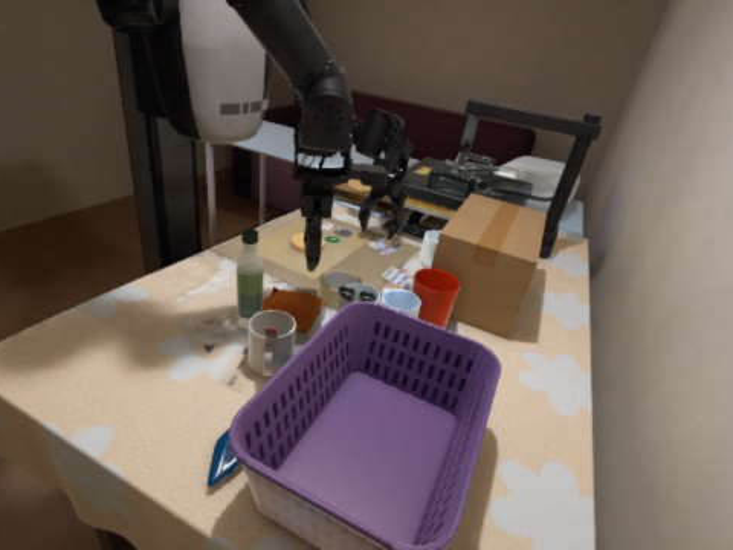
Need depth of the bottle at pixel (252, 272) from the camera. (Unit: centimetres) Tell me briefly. The camera is separated from the bottle at pixel (252, 272) by 74.5 cm.
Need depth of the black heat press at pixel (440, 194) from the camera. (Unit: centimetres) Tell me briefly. The camera is separated from the black heat press at pixel (440, 194) by 124.9 cm.
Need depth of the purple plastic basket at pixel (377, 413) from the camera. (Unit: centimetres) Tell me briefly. The camera is separated from the purple plastic basket at pixel (377, 413) by 67.4 cm.
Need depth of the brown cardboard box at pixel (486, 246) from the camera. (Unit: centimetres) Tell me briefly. The camera is separated from the brown cardboard box at pixel (486, 246) by 84.4 cm.
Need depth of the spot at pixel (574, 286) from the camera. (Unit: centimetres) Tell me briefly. The camera is separated from the spot at pixel (574, 286) by 117.4 cm.
